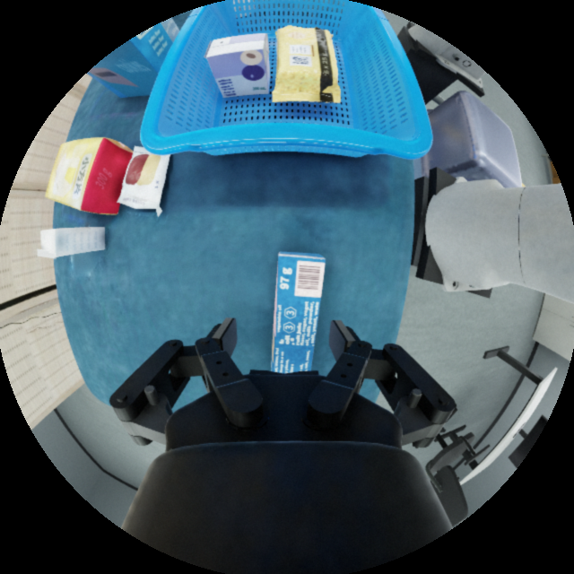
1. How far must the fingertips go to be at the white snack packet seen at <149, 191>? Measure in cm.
It's 24 centimeters.
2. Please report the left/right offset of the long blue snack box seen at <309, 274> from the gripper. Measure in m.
Roughly 0.03 meters to the right.
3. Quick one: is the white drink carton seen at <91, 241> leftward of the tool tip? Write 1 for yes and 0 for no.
1
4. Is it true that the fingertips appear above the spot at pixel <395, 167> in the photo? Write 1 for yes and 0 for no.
0.
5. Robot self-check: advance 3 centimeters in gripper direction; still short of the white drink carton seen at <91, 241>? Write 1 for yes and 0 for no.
1
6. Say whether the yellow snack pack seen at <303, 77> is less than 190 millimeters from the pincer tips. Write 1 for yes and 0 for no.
0
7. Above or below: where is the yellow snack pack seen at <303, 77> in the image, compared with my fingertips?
The yellow snack pack seen at <303, 77> appears above the fingertips in the image.
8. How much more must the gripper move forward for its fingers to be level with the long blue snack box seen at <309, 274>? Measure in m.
Around 0.06 meters to go.
